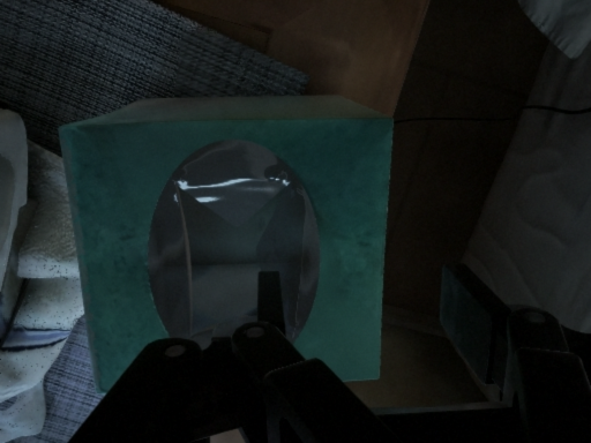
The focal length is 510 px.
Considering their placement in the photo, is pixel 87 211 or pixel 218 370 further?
pixel 87 211

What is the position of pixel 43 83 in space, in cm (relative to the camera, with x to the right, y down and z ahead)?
(-14.4, -7.9, 29.3)

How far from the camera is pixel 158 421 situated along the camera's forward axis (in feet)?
0.32

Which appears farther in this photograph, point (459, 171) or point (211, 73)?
point (459, 171)

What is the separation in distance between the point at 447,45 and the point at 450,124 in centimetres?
13.6

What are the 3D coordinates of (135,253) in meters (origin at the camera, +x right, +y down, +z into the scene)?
(-0.058, 0.012, 0.186)

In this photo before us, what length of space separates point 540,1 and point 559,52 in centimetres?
11.3

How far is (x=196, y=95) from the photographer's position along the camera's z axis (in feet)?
0.97

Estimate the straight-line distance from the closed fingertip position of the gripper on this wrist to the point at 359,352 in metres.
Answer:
0.05

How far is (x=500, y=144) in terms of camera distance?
3.103ft

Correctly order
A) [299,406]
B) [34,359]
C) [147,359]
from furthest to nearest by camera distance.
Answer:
[34,359]
[147,359]
[299,406]

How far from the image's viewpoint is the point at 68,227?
0.927 feet

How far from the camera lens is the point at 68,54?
0.29 meters

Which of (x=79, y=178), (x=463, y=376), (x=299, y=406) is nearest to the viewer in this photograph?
(x=299, y=406)

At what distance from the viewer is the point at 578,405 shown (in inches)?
3.43

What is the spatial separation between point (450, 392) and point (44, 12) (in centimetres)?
75.4

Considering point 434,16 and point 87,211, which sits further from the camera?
point 434,16

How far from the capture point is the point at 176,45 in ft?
0.95

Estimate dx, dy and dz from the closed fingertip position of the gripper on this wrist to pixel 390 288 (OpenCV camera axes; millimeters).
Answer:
(168, 112, 850)

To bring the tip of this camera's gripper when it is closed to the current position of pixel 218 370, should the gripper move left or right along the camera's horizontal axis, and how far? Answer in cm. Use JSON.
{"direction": "left", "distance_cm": 3.9}

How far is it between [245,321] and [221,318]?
129mm

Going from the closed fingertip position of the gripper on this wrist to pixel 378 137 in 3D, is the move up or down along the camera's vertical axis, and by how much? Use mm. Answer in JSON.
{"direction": "up", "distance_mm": 52}

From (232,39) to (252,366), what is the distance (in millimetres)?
225

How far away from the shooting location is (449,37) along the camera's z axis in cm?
88.4

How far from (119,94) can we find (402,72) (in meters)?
0.17

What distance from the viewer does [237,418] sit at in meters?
0.12

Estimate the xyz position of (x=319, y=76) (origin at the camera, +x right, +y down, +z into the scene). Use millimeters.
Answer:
(14, -84, 300)
